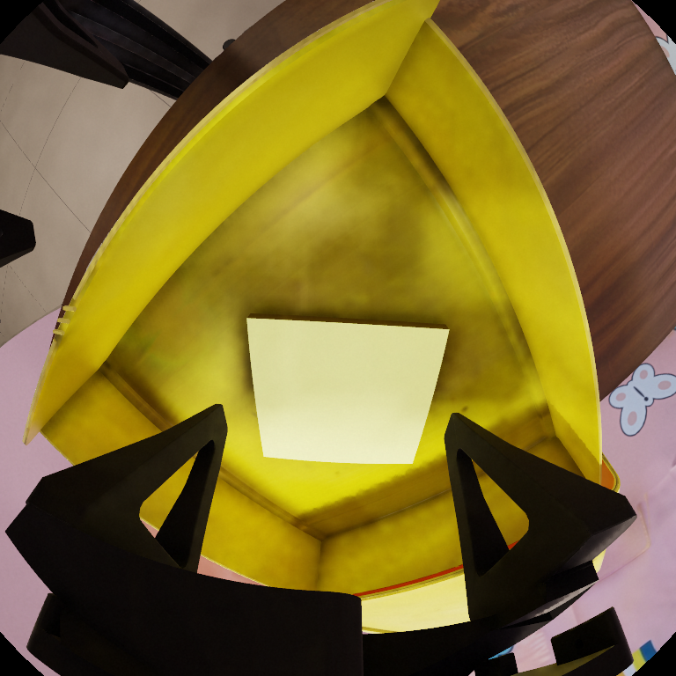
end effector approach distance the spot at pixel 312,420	1.5 centimetres
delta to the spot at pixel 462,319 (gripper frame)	5.0 centimetres to the right, then 3.6 centimetres up, then 2.0 centimetres forward
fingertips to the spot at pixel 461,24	32.3 centimetres
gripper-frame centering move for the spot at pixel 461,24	10.5 centimetres to the right, then 25.5 centimetres up
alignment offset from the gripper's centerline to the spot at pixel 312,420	1.1 centimetres to the left, then 1.2 centimetres down
